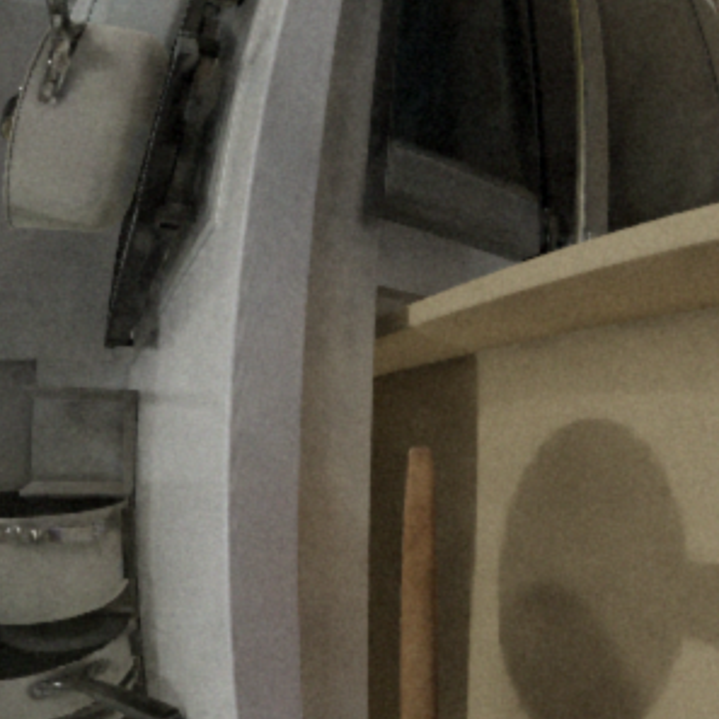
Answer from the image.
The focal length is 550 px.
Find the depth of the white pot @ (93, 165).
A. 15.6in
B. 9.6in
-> A
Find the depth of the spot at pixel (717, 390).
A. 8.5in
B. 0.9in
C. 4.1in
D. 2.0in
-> A
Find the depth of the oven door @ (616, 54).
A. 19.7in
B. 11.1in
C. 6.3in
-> A
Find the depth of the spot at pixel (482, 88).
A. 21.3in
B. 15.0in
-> B
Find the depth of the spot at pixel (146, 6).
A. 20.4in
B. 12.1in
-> A
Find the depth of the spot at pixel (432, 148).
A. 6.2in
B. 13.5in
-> B
